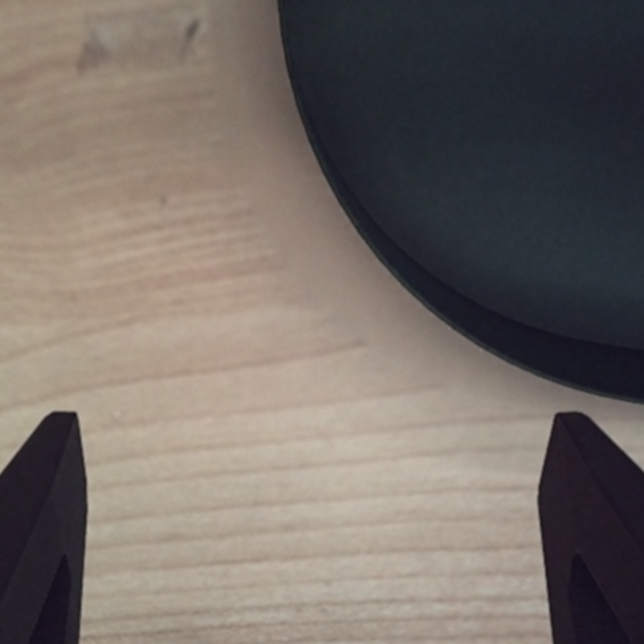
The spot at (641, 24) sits 13.2 cm from the gripper's fingertips.
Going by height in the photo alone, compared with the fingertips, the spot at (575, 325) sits higher.
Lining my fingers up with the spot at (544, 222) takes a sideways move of 4.9 cm right.
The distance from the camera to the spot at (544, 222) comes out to 23.8 cm.
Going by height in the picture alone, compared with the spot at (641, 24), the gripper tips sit lower.
